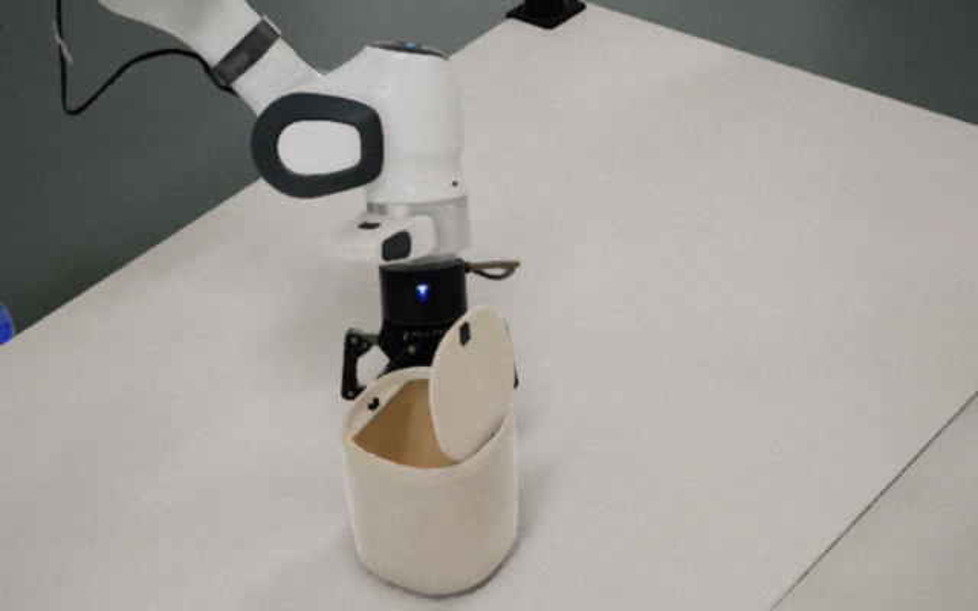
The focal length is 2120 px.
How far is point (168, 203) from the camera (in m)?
3.679
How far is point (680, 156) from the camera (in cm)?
228.5
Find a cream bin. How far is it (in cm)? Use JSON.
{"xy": [422, 426], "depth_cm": 180.9}
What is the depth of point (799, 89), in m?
2.389
